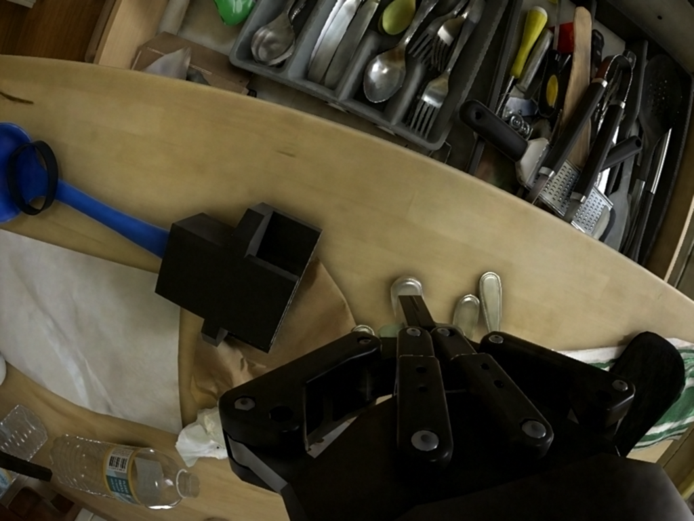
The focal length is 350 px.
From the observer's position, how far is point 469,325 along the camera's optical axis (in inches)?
9.98

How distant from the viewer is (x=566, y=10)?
1.097 ft

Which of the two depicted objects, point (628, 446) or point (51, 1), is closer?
point (628, 446)

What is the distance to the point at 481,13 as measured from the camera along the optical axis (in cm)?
33.5

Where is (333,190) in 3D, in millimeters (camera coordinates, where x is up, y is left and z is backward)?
(47, 9, -231)

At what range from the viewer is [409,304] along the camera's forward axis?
0.15 meters

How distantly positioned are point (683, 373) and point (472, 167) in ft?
1.18

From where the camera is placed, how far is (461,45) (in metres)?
0.34

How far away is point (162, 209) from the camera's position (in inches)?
9.20

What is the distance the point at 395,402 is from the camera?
0.289ft

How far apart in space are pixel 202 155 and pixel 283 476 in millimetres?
214

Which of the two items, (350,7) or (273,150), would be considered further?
(350,7)

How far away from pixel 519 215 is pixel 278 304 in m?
0.18

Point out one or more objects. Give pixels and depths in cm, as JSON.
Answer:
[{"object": "dark kitchen utensil", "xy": [634, 252], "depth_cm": 38.4}, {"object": "dark slotted spoon", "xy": [648, 122], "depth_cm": 35.9}]

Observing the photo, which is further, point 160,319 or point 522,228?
point 160,319

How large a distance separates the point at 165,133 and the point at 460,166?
326 mm

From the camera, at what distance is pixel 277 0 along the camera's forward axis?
1.073 ft

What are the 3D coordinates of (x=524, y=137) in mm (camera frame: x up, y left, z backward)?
(150, -217, -375)
